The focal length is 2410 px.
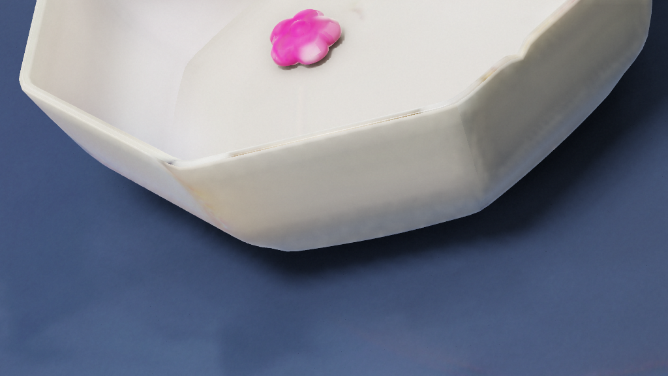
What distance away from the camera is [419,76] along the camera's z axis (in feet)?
2.920

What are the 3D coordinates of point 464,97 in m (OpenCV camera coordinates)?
(0.041, -0.028, 0.752)

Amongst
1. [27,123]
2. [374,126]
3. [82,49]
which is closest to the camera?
[374,126]

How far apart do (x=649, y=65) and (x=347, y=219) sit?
13.9 centimetres

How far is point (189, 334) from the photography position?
0.840 metres

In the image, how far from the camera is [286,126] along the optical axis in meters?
0.893

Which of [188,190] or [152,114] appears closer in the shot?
[188,190]

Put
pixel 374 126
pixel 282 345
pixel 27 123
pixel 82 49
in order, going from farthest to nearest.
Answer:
pixel 27 123, pixel 82 49, pixel 282 345, pixel 374 126

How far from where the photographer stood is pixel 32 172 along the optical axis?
936 millimetres

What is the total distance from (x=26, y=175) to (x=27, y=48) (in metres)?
0.093

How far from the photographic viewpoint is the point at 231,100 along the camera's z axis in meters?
0.914

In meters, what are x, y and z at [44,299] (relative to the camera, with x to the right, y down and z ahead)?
(-0.105, 0.041, 0.878)

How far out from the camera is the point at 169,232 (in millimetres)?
884

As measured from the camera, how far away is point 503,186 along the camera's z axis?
0.812m

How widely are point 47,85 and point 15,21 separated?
17.0 centimetres

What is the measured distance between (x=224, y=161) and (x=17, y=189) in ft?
0.604

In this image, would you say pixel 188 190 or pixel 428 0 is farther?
pixel 428 0

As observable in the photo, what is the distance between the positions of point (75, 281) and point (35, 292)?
16 millimetres

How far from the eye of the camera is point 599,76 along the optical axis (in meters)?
0.807

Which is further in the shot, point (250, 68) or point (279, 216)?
point (250, 68)

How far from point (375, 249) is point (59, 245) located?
0.129m

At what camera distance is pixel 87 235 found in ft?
2.944

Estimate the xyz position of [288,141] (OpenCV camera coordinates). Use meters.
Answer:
(-0.015, -0.015, 0.764)
